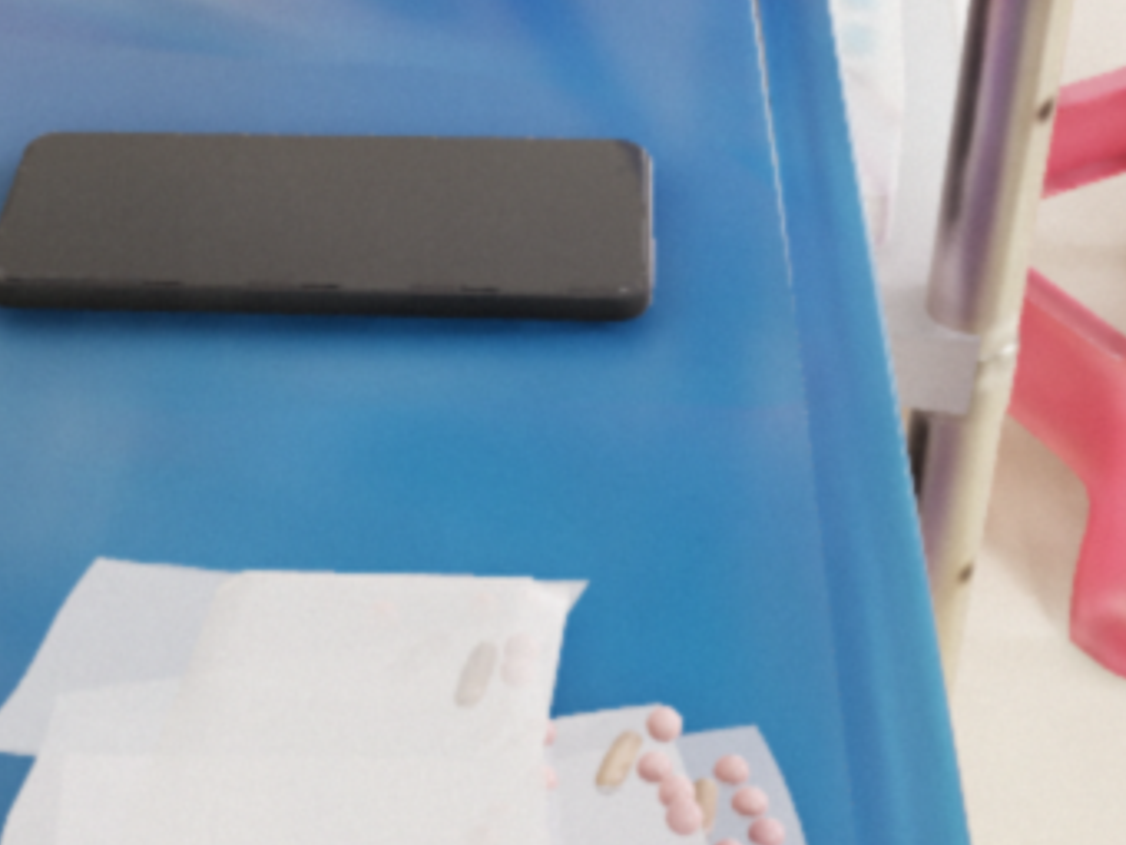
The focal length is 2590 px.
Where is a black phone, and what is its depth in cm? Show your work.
Position in the image: (67, 253)
Edge pixels: (0, 221), (652, 230)
Apparent size = √((652 − 0)² + (230 − 221)²) = 652 px
Physical size ≈ 15.2 cm
Depth = focal length × physical size ÷ apparent size = 2590 × 15.2 ÷ 652 = 60.4 cm
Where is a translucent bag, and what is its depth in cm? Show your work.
Position in the image: (442, 737)
Edge pixels: (169, 714), (545, 726)
Apparent size = √((545 − 169)² + (726 − 714)²) = 376 px
Physical size ≈ 6.6 cm
Depth = focal length × physical size ÷ apparent size = 2590 × 6.6 ÷ 376 = 45.5 cm
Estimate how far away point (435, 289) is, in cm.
57.8
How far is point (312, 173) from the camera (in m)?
0.62
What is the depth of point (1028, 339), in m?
1.57
